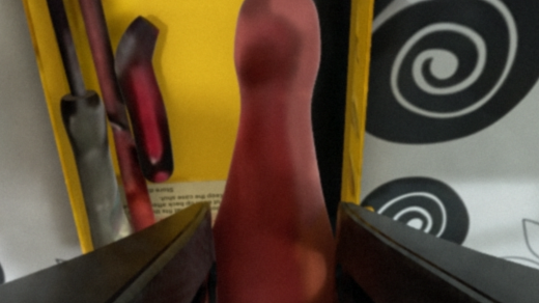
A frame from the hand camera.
**Seen from my wrist camera, is the red knife at (138, 36) above or below my line, and how far?**
Target offset 1.3 inches up.

**Left or right: where is the red knife at (138, 36) relative to the jaws?**
The answer is left.

**What's the approach distance from the fingertips to the red knife at (138, 36)?**
2.3 inches along the approach axis.

